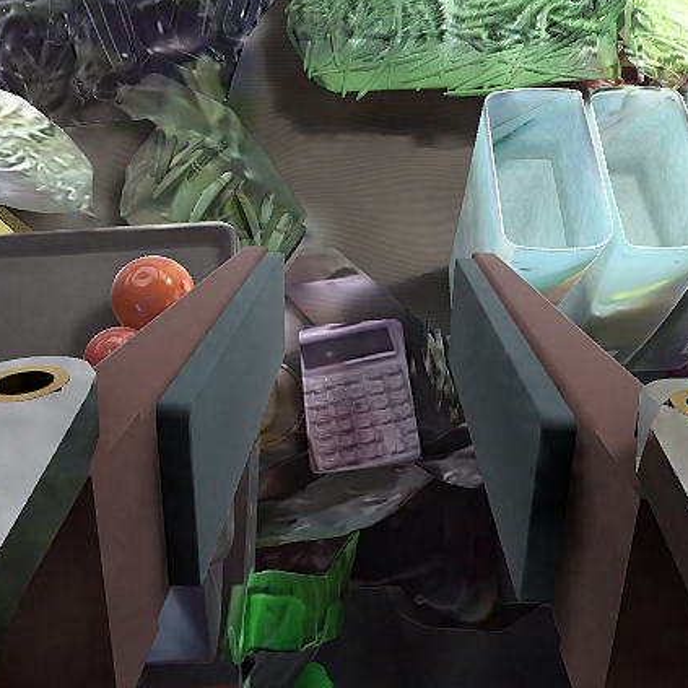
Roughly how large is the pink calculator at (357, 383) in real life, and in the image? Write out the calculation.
Real span ≈ 14.8 cm
Opposite edges: (352, 322), (366, 468)
Span in pixels = √((366 − 352)² + (468 − 322)²) = 147 px
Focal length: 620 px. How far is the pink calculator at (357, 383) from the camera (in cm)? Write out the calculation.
Distance from the camera = focal length × real span / span in pixels = 620 × 14.8 / 147 = 62.4 cm
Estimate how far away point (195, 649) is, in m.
0.443
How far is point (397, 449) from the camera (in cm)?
60.8
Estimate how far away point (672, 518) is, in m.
0.035
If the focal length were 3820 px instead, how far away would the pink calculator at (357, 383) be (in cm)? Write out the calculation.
Distance from the camera = focal length × real span / span in pixels = 3820 × 14.8 / 147 = 384.6 cm
